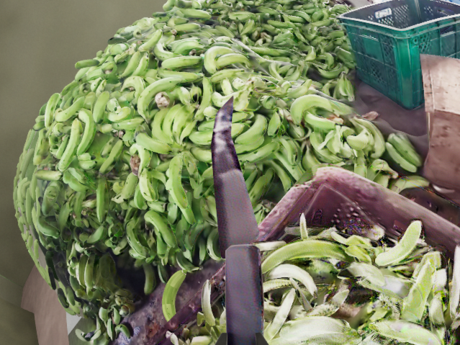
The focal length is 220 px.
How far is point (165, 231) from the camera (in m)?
0.559
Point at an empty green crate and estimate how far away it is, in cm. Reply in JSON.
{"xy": [410, 21], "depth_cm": 55.8}
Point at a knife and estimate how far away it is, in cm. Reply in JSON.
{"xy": [241, 344], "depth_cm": 10.0}
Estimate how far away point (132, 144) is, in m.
0.616
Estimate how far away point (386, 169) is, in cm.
45.4
